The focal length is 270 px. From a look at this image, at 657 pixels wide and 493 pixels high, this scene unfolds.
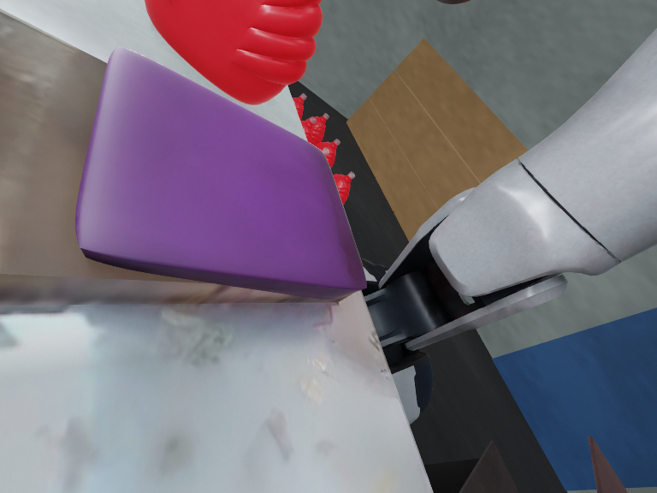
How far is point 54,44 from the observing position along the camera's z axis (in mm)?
115

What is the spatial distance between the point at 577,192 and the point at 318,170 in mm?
391

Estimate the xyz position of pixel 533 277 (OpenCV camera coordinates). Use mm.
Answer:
(308, 47, 409)

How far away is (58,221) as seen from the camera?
8.4 cm

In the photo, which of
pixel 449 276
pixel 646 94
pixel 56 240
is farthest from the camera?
pixel 449 276

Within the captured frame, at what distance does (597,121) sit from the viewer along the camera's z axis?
364 mm

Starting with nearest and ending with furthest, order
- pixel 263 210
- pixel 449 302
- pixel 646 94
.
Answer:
pixel 263 210 → pixel 646 94 → pixel 449 302

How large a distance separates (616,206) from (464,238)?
182 mm

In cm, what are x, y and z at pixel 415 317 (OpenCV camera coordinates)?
(25.3, 20.8, 79.2)

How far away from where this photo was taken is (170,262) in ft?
0.30

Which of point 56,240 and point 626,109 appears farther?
point 626,109

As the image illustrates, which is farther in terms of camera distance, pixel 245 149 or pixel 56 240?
pixel 245 149

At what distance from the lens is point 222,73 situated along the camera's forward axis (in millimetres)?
217

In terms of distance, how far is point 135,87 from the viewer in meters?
0.11

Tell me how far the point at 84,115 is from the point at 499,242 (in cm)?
48.1

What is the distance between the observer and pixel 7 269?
71mm

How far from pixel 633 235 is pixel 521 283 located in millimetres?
143

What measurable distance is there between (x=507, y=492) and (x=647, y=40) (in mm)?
760

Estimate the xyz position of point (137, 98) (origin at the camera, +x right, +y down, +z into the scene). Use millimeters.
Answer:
(-79, -61, 112)

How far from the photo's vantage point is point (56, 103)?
0.336 ft

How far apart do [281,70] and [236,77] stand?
0.04m

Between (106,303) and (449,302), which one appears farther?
(449,302)

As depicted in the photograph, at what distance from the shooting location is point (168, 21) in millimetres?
199
